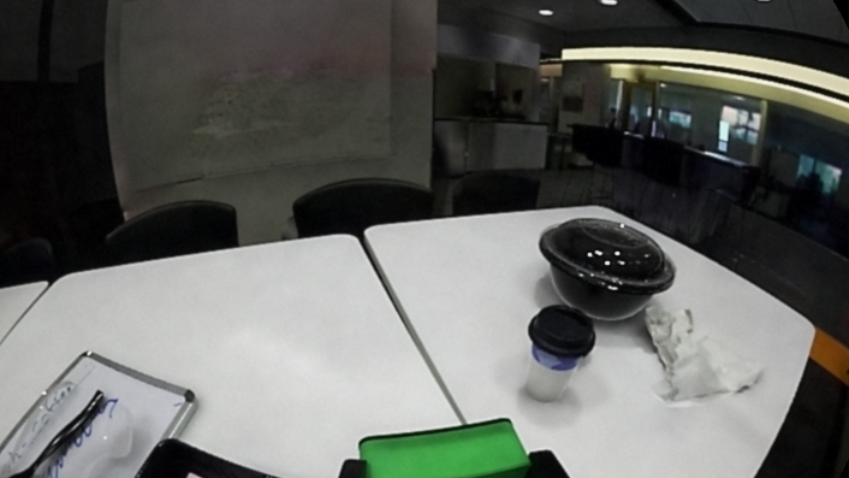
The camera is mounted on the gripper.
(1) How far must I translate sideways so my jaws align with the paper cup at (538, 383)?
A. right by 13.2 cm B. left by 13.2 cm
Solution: A
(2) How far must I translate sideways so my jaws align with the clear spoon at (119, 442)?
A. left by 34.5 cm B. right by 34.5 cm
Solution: A
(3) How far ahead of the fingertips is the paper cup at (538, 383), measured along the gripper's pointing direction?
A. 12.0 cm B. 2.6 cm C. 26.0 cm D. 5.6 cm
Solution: C
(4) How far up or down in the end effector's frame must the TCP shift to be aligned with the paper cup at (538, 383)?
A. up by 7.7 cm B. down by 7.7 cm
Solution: B
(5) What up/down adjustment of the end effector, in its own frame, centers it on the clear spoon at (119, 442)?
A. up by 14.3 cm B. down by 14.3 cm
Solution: B
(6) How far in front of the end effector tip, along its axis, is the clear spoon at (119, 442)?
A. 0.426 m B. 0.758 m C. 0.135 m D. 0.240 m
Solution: C
